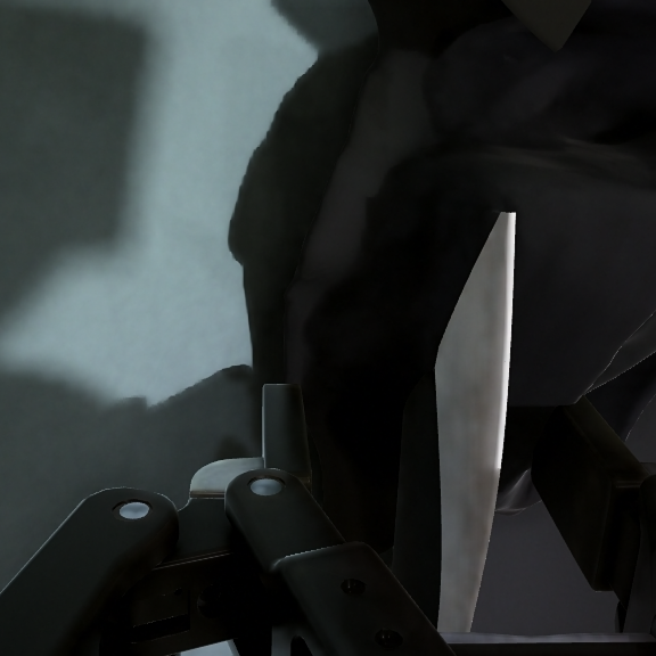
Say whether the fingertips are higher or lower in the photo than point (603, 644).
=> The fingertips are higher in the photo.
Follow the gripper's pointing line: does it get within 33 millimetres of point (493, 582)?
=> no
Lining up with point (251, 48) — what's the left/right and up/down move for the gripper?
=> 32 millimetres to the left and 72 millimetres up in the tool frame.
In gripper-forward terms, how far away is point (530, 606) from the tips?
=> 36 millimetres from the fingertips.
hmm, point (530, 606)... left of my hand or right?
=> Right, no doubt.
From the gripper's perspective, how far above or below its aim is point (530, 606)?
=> Offset is 75 millimetres down.
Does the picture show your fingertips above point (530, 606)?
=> Yes.
